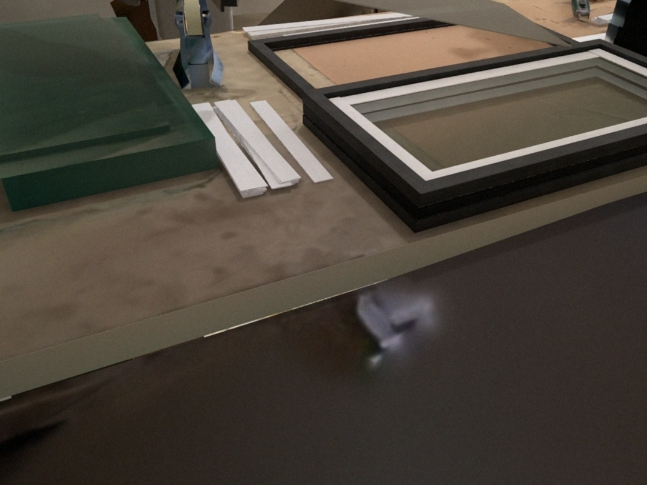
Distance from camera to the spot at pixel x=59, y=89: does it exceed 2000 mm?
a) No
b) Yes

a

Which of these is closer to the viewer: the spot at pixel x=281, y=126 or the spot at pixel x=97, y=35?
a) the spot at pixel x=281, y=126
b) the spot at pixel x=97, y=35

a

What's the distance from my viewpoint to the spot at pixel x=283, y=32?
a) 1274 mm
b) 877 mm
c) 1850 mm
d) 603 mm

a

